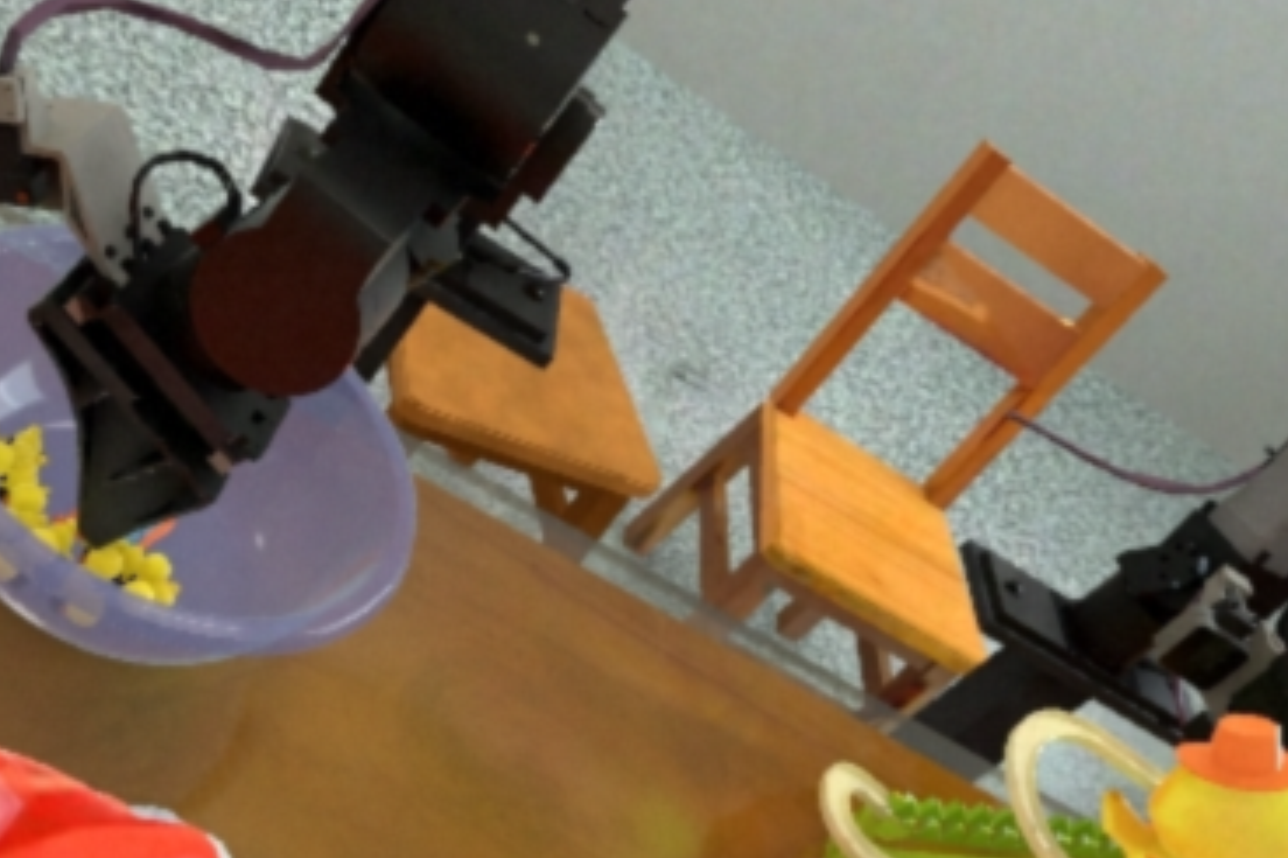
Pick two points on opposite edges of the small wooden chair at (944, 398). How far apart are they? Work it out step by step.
Real size ≈ 63.8 cm
Endpoints: (777, 630), (1078, 214)
Size in the image = sqrt((1078 - 777)^2 + (630 - 214)^2) = 513 px
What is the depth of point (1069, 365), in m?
1.608
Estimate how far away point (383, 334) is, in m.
0.996
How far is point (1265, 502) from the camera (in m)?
1.018
